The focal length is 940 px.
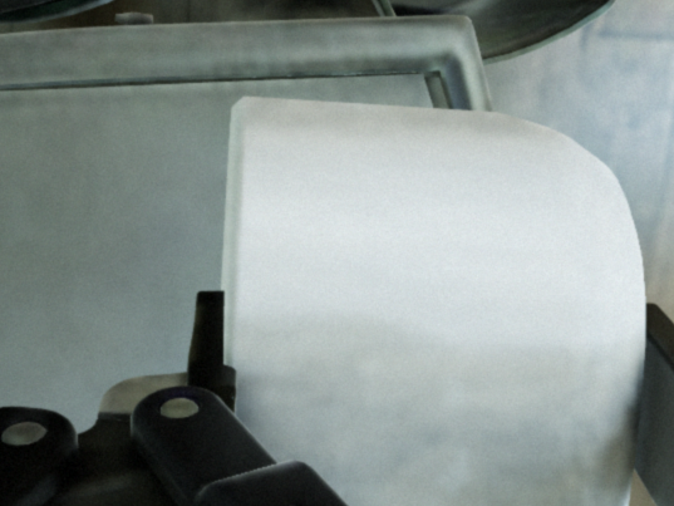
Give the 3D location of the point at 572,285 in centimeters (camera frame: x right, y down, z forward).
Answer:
(3.5, 0.5, 13.9)

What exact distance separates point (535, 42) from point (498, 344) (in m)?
0.643

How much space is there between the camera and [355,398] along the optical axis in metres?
0.135

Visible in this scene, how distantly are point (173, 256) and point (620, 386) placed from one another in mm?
281

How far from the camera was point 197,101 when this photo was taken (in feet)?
1.276

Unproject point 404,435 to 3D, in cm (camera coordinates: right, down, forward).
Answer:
(1.0, 2.6, 13.7)

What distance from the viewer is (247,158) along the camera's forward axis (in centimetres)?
13.9

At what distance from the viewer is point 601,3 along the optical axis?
0.739 meters

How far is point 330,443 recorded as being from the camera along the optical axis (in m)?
0.135

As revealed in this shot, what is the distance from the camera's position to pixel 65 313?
400 millimetres

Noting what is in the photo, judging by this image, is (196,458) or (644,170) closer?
(196,458)

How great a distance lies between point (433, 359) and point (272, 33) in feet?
0.937

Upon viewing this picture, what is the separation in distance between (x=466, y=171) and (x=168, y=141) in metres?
0.264

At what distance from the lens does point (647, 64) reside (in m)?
1.025

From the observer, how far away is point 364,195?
139 mm

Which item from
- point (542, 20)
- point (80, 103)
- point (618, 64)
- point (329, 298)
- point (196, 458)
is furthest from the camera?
point (618, 64)

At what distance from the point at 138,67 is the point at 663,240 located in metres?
0.824

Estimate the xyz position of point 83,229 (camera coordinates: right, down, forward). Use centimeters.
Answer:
(-10.7, -1.0, 39.2)

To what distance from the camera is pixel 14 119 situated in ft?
1.251

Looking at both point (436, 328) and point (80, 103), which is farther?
point (80, 103)

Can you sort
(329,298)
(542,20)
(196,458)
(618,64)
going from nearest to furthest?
(196,458) → (329,298) → (542,20) → (618,64)

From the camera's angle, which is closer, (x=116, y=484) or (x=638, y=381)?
(x=116, y=484)

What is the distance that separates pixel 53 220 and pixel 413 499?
287 millimetres
